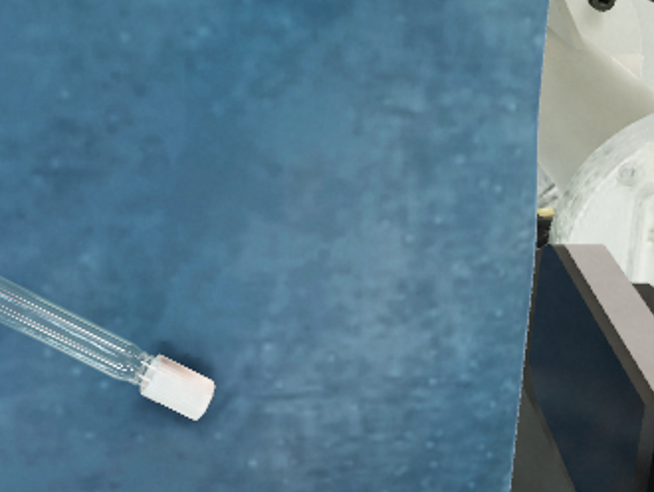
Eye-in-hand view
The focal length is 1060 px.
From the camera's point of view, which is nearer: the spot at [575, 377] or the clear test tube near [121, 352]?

spot at [575, 377]

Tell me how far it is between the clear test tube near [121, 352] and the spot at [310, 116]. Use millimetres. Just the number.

129

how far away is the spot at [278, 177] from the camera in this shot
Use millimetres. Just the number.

440

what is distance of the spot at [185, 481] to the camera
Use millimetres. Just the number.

502

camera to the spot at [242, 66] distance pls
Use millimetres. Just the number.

417

